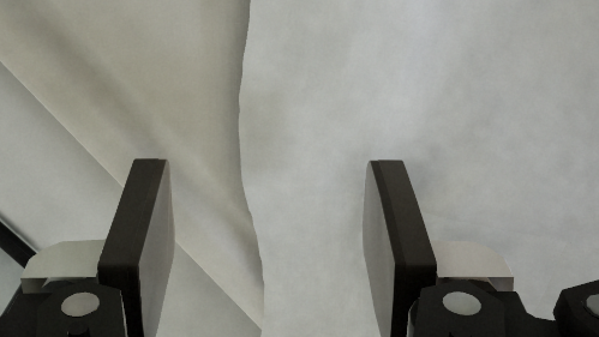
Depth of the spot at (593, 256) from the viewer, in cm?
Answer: 16.1 cm
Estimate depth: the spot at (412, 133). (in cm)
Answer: 16.6 cm
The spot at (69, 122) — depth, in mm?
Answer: 172 mm
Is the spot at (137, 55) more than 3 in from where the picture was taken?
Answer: yes
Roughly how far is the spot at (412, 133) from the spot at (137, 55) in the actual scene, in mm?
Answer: 67 mm
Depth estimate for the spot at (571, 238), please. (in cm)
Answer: 16.0 cm
